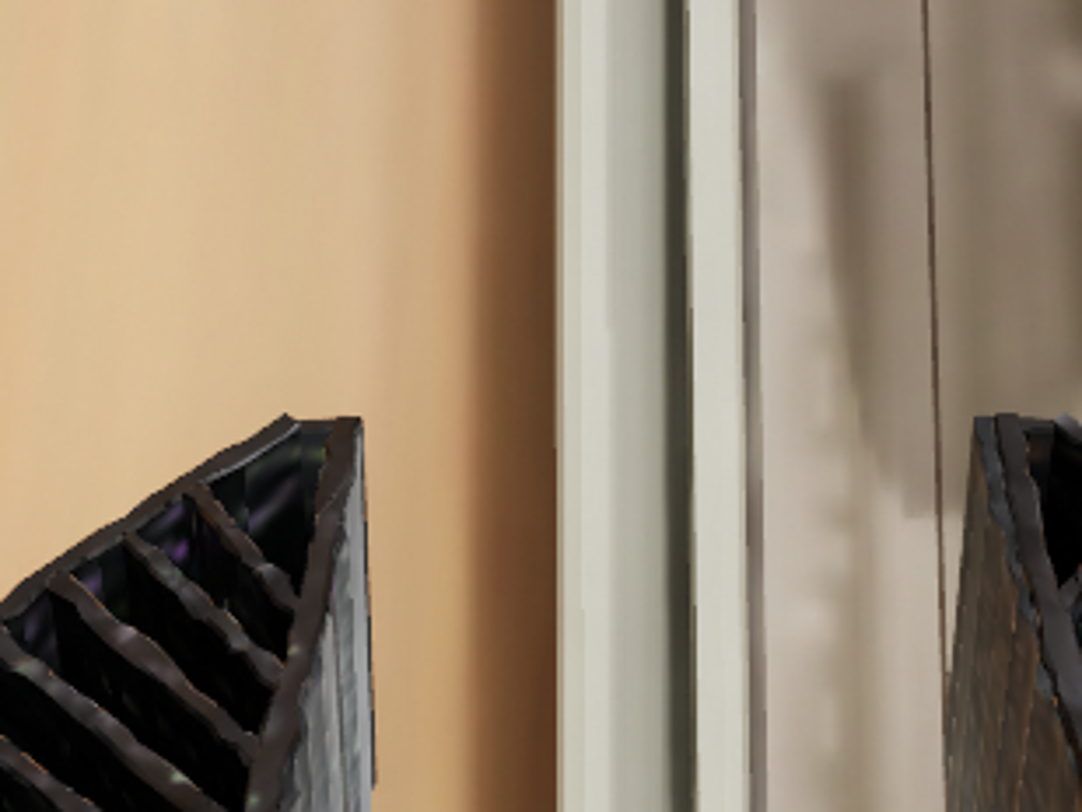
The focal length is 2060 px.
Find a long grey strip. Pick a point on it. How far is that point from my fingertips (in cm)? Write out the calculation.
Where the fingertips would meet: pixel (659, 599), depth ≈ 10.9 cm
Long grey strip: pixel (653, 701), depth ≈ 12.9 cm
Forward = object depth - fingertip depth = 12.9 - 10.9 = 2.0 cm
Right of the fingertips ≈ 0.0 cm
Down from the fingertips ≈ 1.0 cm
Total distance = sqrt(forward^2 + right^2 + down^2) = sqrt(2.0^2 + 0.0^2 + 1.0^2) = 2.2 cm
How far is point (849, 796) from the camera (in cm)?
12.4
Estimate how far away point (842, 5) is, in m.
0.13
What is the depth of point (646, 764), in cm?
12.9
